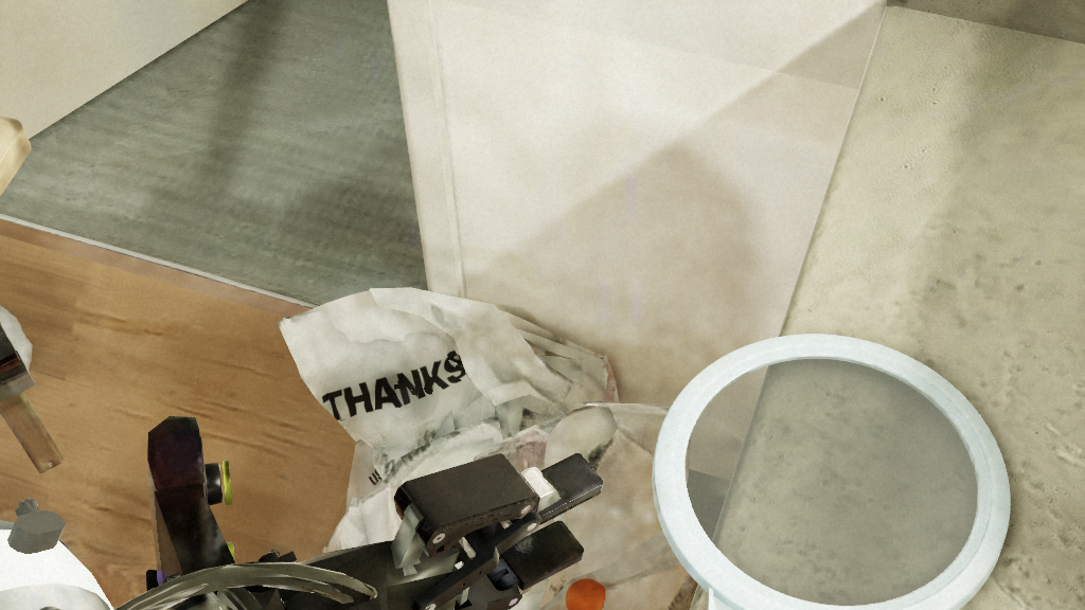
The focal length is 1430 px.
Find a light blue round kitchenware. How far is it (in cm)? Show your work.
Location: (788, 448)
Edge pixels: (652, 471), (1006, 471)
Apparent size = 1006 - 652 = 354 px
Physical size ≈ 18.5 cm
Depth = focal length · physical size / apparent size = 1430 · 18.5 / 354 = 74.7 cm
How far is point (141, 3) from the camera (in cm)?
216.1
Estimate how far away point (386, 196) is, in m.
2.075
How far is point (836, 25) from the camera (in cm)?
105.1
